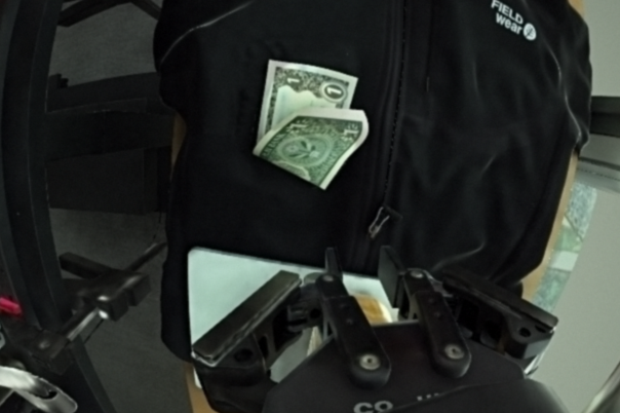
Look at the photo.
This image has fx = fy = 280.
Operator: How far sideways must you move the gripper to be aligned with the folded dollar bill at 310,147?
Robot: 1.2 inches left
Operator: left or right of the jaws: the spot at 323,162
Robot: left
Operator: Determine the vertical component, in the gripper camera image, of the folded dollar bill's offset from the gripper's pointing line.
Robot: 2.6 inches up
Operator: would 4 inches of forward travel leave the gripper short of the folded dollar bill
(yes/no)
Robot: no
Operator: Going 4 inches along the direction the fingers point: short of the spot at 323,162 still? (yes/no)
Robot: no
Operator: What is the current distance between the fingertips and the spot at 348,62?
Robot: 5.9 inches
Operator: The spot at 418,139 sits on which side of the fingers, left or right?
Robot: right
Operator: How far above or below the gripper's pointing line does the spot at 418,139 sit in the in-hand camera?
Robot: 3.0 inches up
